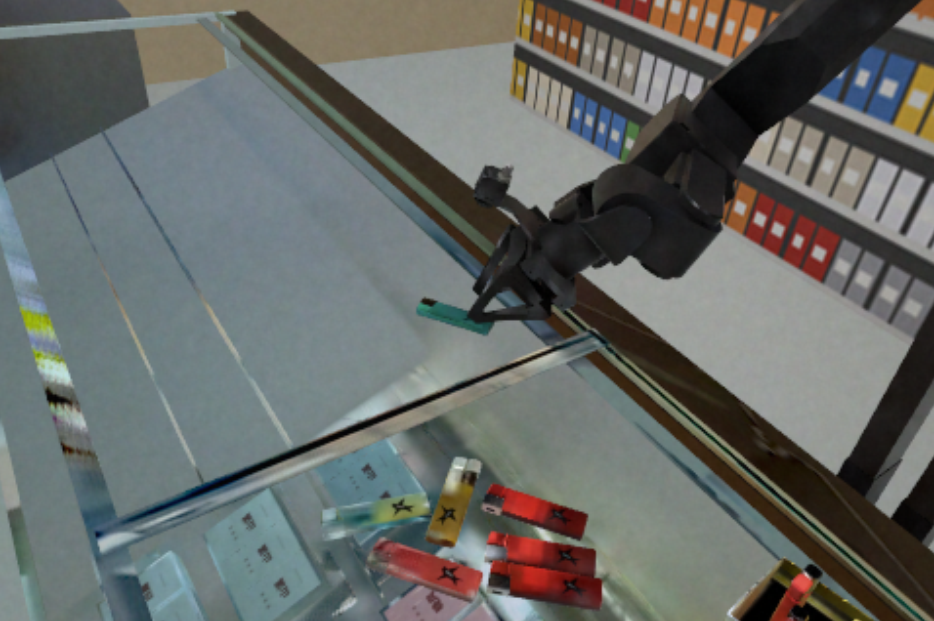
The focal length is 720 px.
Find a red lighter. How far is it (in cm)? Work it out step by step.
Position in the image: (573, 530)
Opposite edges: (484, 495), (586, 528)
Size in pixels = sqrt((586 - 484)^2 + (528 - 495)^2) = 107 px
Physical size ≈ 8.1 cm
Distance from the camera = focal length * physical size / size in pixels = 720 * 8.1 / 107 = 54.5 cm
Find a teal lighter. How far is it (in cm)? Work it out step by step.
Position in the image: (428, 309)
Opposite edges: (418, 305), (492, 327)
Size in pixels = sqrt((492 - 418)^2 + (327 - 305)^2) = 77 px
Physical size ≈ 8.2 cm
Distance from the camera = focal length * physical size / size in pixels = 720 * 8.2 / 77 = 76.7 cm
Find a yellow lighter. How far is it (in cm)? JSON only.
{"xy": [456, 512], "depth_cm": 54.7}
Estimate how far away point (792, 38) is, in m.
0.767
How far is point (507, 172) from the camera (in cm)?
63.0
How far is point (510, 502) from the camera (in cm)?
56.0
